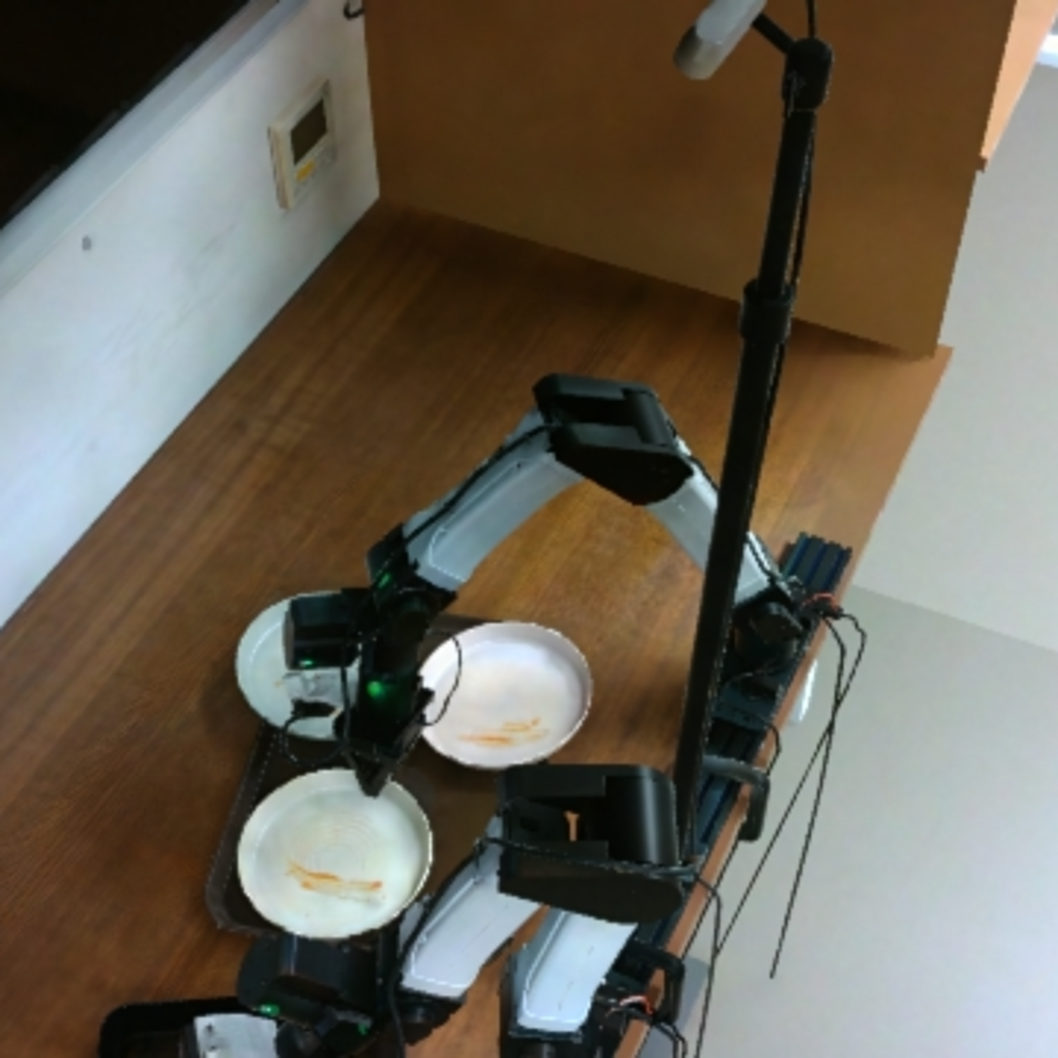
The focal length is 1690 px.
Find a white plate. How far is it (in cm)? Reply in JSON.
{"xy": [348, 841], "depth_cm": 163.7}
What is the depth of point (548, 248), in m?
2.253
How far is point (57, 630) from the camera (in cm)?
182.9
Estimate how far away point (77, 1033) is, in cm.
151.7
